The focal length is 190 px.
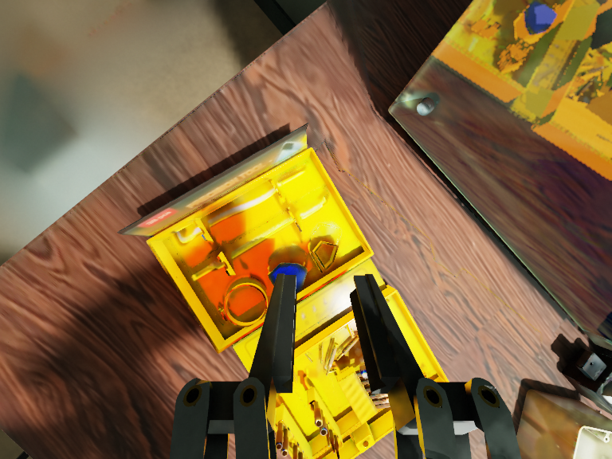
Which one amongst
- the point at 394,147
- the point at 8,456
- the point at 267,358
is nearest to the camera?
the point at 267,358

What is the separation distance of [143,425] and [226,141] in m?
0.259

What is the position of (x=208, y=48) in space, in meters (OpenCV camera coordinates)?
(-0.467, -0.868, 0.886)

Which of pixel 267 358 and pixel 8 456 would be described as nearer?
pixel 267 358

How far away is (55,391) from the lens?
156mm

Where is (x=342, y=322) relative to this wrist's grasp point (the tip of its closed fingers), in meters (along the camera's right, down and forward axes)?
(0.020, 0.044, 0.037)

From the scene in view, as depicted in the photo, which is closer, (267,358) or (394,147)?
(267,358)

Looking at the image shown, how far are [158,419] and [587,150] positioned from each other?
1.145 ft

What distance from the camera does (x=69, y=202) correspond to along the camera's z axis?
0.840 metres

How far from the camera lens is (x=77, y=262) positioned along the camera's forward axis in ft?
0.516

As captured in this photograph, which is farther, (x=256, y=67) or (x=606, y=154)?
(x=256, y=67)

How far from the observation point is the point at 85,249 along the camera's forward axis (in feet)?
0.517

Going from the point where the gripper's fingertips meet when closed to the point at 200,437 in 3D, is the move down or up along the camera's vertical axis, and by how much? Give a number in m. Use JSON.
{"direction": "down", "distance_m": 0.027}

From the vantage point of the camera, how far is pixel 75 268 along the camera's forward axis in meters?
0.157

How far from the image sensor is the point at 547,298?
190 millimetres

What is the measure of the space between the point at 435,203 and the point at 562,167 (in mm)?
78

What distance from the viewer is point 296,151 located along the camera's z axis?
0.153 meters

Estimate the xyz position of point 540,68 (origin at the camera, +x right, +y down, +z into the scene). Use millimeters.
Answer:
(110, -75, 87)

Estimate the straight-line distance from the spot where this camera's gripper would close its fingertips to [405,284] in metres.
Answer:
0.100

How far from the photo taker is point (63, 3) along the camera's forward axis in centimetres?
84.0

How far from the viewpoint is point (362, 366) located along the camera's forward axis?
0.517ft

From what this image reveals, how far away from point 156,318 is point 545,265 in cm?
34.8

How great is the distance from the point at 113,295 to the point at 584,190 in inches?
13.42

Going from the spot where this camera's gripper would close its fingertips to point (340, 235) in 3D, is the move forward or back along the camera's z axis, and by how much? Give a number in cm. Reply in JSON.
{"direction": "forward", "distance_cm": 4.2}

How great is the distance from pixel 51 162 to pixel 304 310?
4.521ft

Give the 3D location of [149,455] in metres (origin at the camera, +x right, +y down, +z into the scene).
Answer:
(-0.136, 0.197, 0.161)

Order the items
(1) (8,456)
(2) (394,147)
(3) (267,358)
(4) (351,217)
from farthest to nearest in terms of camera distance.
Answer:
1. (1) (8,456)
2. (2) (394,147)
3. (4) (351,217)
4. (3) (267,358)
